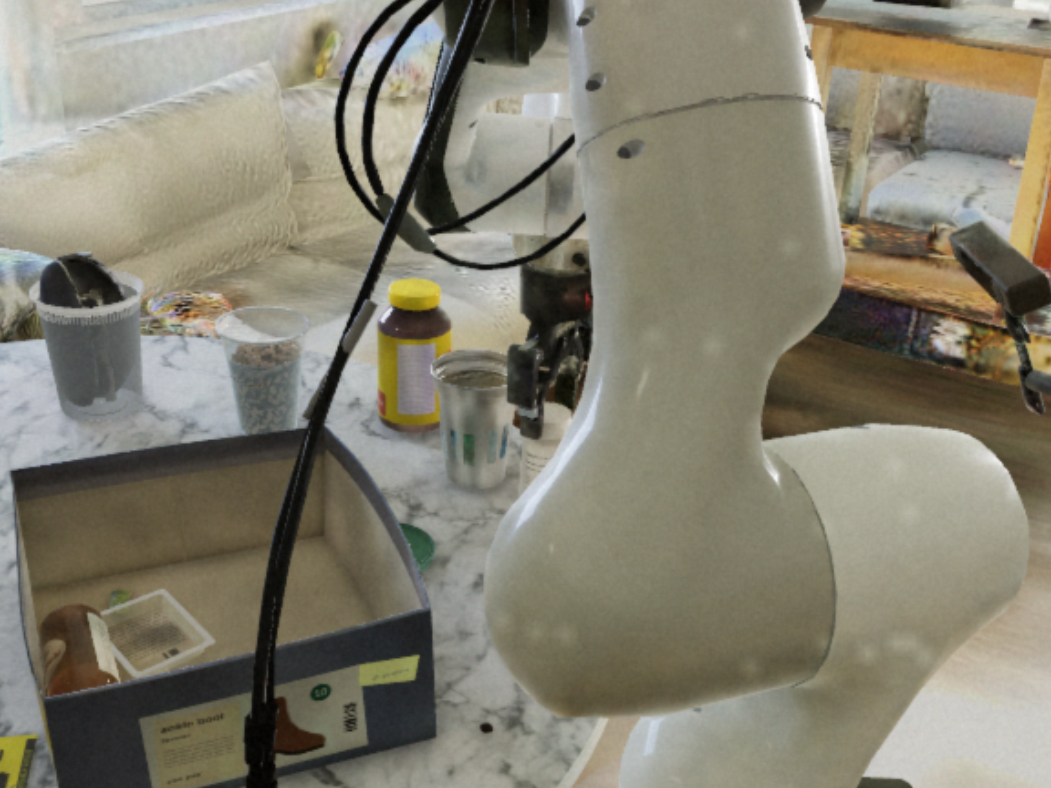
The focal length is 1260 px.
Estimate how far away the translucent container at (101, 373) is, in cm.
128.7
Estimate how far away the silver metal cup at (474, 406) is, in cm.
130.5
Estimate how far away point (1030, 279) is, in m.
1.082
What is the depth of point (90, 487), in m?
1.080
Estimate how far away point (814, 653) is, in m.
0.526
